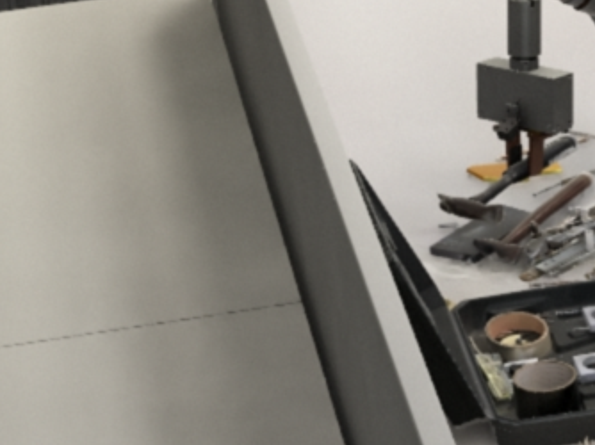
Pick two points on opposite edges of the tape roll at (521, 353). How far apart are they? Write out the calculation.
Physical span: about 8.5 cm
Edge pixels: (486, 339), (548, 333)
Apparent span = sqrt((548 - 486)^2 + (339 - 333)^2) = 62 px
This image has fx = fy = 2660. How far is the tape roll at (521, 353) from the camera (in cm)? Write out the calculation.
Distance from the camera = focal length * physical span / apparent span = 2660 * 8.5 / 62 = 364.7 cm
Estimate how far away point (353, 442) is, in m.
3.50
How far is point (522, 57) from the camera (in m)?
3.80
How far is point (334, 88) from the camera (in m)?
4.57
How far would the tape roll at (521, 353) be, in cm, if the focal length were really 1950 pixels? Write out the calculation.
Distance from the camera = focal length * physical span / apparent span = 1950 * 8.5 / 62 = 267.3 cm
